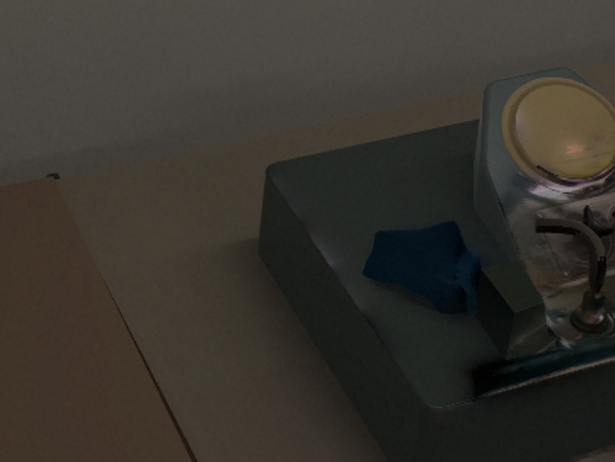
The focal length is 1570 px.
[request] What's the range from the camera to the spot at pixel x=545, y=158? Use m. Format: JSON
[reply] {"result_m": 1.73}
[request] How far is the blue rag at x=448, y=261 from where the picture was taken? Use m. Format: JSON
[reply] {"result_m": 1.67}
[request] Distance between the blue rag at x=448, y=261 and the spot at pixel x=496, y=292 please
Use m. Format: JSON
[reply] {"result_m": 0.12}
